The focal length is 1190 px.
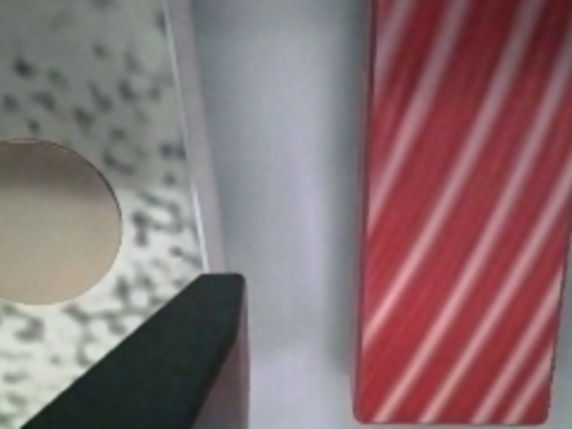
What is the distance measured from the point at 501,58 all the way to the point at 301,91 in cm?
2.5

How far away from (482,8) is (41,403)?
67mm

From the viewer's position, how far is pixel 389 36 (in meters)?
0.131

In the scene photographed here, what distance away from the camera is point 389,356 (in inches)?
5.85

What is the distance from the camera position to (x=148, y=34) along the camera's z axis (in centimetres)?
11.8

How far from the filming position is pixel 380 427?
16.6 centimetres

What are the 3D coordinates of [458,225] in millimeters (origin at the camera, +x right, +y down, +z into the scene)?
(20, 1, 141)

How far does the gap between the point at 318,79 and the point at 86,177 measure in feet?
0.113

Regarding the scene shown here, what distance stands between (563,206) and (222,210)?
0.042 m

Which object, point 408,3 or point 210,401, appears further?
point 408,3

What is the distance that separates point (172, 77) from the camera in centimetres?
12.0

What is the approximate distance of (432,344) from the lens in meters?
0.148

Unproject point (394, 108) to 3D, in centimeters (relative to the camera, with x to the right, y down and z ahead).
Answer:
(1.2, -1.2, 13.5)

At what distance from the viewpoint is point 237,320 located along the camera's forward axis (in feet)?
0.304

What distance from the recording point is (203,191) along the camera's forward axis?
0.430ft

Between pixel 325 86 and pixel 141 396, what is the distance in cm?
7.3

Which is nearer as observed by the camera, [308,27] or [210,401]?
[210,401]

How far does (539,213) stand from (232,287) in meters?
0.053

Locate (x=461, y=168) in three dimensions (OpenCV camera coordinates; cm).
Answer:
(2.0, -0.5, 13.8)

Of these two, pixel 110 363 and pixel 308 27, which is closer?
pixel 110 363

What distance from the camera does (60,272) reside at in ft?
0.422
